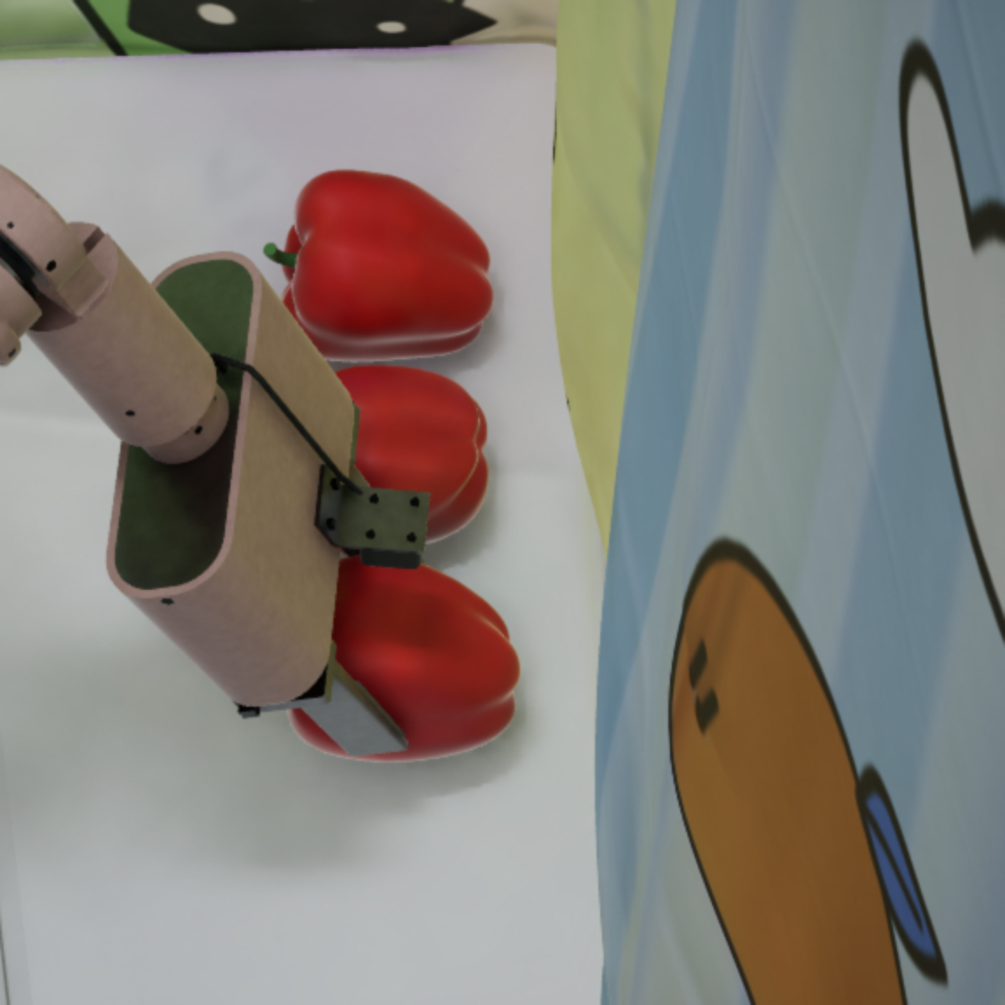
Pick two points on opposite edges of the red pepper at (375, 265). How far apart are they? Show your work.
True size ≈ 9.1 cm
Edge pixels: (281, 265), (490, 265)
Size in the image = 490 − 281 = 209 px
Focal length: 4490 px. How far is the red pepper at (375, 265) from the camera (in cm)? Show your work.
Distance from the camera = focal length × true size / size in the image = 4490 × 9.1 / 209 = 195.5 cm
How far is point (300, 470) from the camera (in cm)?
173.3
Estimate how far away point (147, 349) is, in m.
1.636
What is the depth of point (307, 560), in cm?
172.9
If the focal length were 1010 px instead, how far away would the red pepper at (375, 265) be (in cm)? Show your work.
Distance from the camera = focal length × true size / size in the image = 1010 × 9.1 / 209 = 44.0 cm
